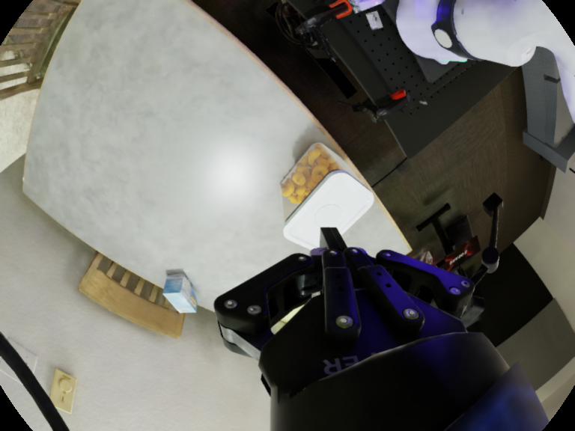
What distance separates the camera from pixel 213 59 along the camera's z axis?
34.1 cm

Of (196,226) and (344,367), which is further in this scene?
(196,226)

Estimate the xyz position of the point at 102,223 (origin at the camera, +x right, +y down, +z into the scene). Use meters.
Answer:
(-0.543, 0.023, 0.525)

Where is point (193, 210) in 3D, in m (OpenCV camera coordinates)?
(-0.235, -0.012, 0.544)

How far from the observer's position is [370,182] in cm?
146.8

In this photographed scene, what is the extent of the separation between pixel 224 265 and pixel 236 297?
0.63m

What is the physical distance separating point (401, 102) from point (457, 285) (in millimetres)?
445

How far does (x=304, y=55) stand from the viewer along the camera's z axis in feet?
3.10

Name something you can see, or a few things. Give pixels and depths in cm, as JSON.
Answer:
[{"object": "blue box", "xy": [180, 286], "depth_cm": 64.2}, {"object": "wooden chair", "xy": [89, 282], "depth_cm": 53.8}, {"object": "white lid", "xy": [337, 209], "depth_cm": 38.7}, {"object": "clear container", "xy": [292, 183], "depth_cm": 46.0}]

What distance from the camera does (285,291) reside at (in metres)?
0.12

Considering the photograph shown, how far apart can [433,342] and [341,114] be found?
4.252 feet

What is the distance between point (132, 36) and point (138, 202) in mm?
396

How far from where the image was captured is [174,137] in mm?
424

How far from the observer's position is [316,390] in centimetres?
3.9

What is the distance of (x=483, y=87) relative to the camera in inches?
16.35

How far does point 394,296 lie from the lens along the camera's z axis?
80mm

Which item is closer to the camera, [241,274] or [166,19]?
[166,19]

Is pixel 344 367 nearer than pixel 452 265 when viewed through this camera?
Yes
